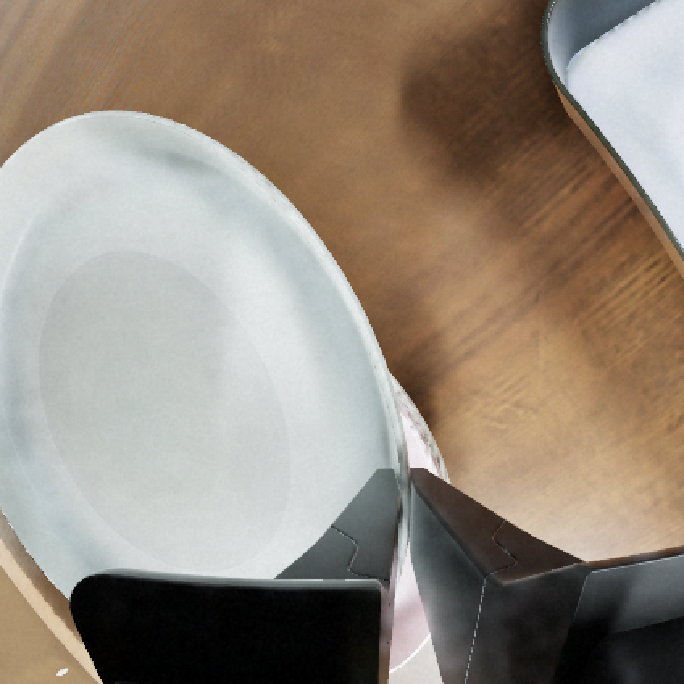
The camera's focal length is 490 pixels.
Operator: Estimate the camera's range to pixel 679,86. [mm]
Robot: Around 112 millimeters.
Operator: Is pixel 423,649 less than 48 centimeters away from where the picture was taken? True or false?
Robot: True.
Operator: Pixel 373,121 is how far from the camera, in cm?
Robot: Around 16.1 centimeters.
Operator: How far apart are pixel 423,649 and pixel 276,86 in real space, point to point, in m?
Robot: Around 0.251 meters.
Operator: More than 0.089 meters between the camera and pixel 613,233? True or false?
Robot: True.
